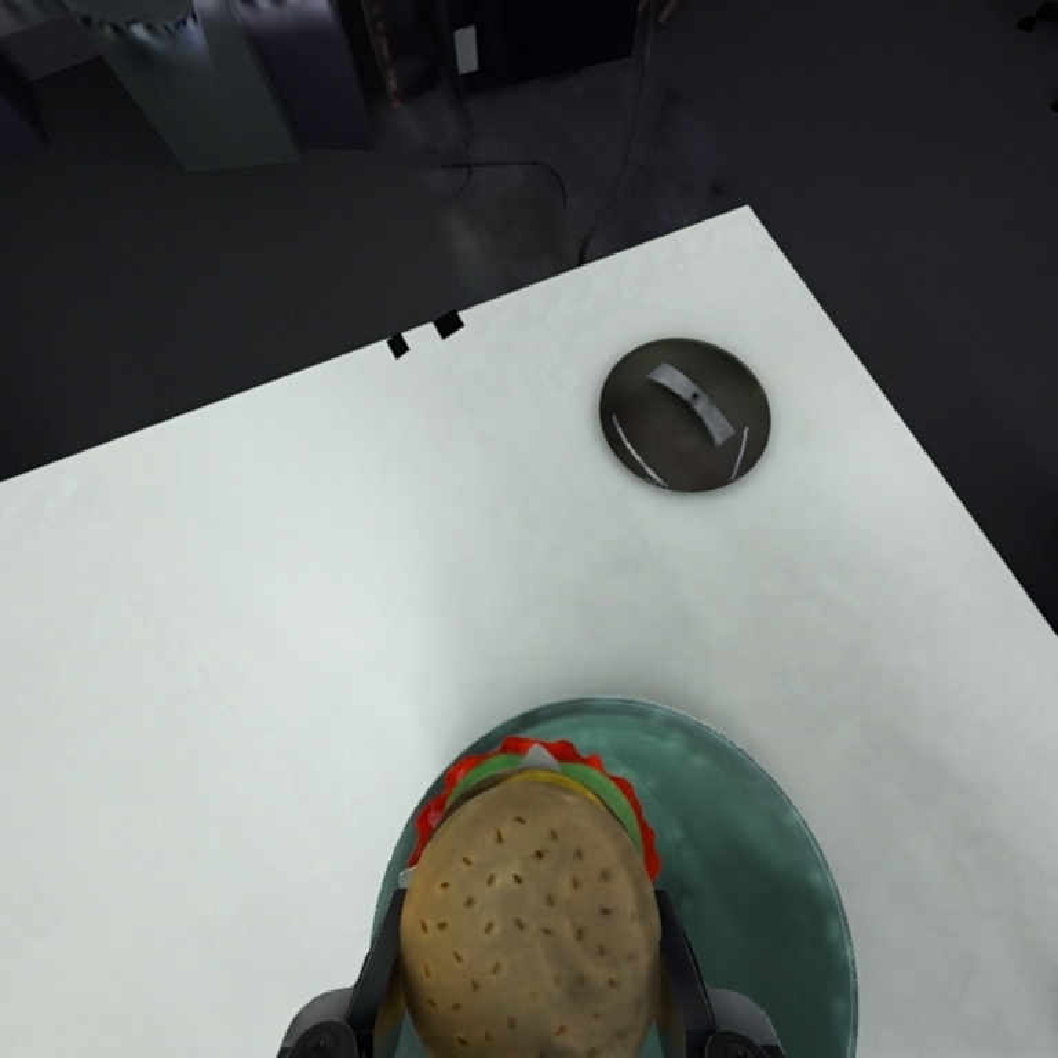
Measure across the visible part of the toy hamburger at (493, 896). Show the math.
Real size ~ 6.1 cm
Edges: (405, 896), (655, 896)
Apparent size = 655 - 405 = 250 px
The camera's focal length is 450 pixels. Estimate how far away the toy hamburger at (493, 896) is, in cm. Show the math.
Depth = focal length * real size / apparent size = 450 * 6.1 / 250 = 11.0 cm
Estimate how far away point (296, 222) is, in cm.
130.6
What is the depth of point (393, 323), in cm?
122.1
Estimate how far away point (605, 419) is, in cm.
29.5
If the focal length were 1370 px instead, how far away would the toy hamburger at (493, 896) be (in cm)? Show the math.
Depth = focal length * real size / apparent size = 1370 * 6.1 / 250 = 33.4 cm
